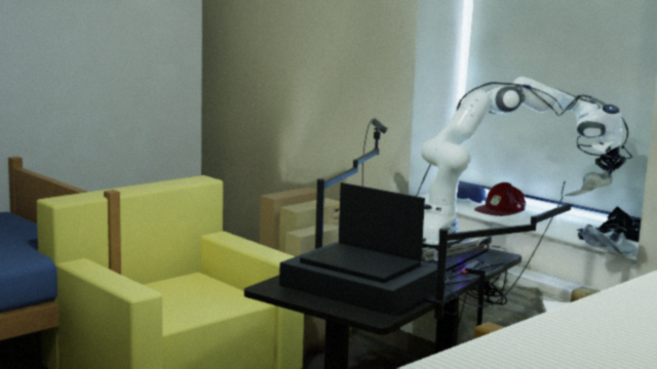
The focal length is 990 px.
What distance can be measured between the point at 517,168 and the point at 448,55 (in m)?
0.648

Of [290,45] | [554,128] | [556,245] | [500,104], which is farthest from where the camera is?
[290,45]

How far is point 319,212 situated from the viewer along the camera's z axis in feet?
12.590

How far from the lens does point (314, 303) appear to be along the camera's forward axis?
11.104ft

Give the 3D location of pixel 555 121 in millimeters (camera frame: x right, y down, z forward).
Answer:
(1061, -295, 4604)

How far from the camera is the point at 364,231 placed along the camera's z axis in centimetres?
364.9

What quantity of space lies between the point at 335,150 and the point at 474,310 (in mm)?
1204

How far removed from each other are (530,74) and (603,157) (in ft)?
2.228

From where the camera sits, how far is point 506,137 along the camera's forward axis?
4.800 m

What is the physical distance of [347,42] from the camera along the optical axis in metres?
4.971

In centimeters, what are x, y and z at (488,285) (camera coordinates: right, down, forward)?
(65.7, 41.6, 406.1)

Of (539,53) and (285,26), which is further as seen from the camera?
(285,26)

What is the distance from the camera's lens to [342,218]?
369.9 centimetres

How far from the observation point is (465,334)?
447.8 cm

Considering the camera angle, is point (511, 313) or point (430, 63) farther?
point (430, 63)

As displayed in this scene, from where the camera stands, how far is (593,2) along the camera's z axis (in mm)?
4393

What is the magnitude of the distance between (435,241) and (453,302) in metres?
0.360
